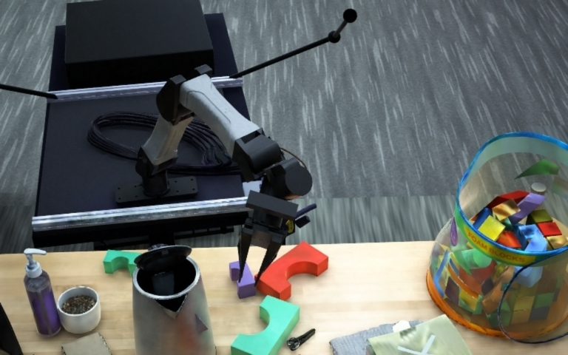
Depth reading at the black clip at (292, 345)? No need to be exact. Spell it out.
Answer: One hundred fifty-seven centimetres
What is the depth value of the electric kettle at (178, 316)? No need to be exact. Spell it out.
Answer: One hundred forty-one centimetres
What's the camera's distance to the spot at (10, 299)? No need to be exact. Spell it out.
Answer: One hundred sixty-eight centimetres
